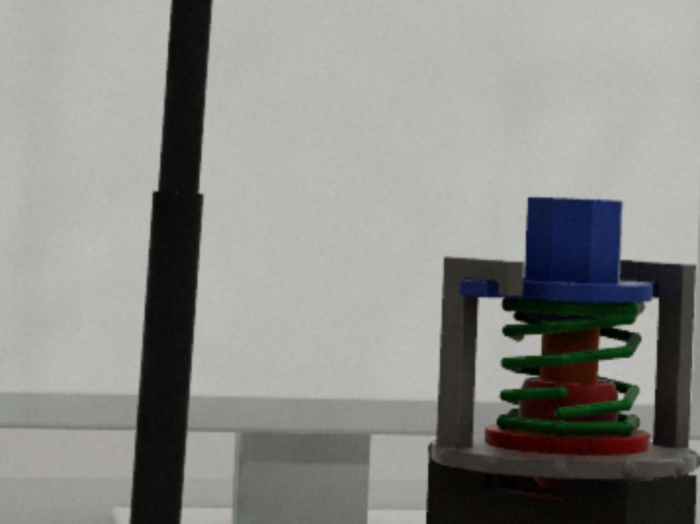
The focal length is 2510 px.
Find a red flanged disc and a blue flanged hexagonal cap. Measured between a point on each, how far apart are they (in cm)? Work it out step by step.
Red flanged disc: at (519, 440), depth ≈ 59.0 cm
Blue flanged hexagonal cap: at (562, 239), depth ≈ 59.5 cm
Difference in the image plane ≈ 4.8 cm
Depth difference = 59.5 − 59.0 = 0.5 cm
Straight-line distance = √(difference in the image plane² + depth difference²) = √(4.8² + 0.5²) = 4.8 cm
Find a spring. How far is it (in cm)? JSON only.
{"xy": [622, 315], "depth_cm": 59.5}
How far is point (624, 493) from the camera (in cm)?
57.5
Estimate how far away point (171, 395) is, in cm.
115.3
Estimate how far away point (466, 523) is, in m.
0.610
